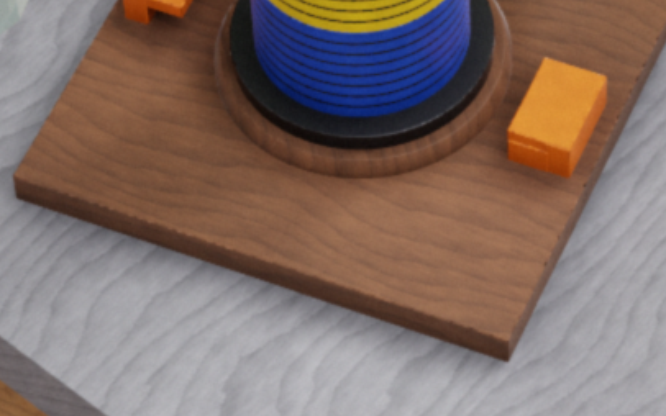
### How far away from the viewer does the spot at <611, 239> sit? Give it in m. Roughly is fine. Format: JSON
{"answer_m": 0.95}

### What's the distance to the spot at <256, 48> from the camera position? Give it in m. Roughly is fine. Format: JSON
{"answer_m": 0.95}

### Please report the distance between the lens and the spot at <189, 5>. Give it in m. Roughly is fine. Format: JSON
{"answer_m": 0.98}

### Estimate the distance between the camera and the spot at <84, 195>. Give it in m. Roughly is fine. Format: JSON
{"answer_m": 0.95}

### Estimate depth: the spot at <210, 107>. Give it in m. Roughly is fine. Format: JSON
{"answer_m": 0.96}

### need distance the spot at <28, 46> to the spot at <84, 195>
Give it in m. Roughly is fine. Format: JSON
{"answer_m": 0.05}

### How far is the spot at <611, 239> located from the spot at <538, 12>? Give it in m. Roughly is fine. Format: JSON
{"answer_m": 0.06}

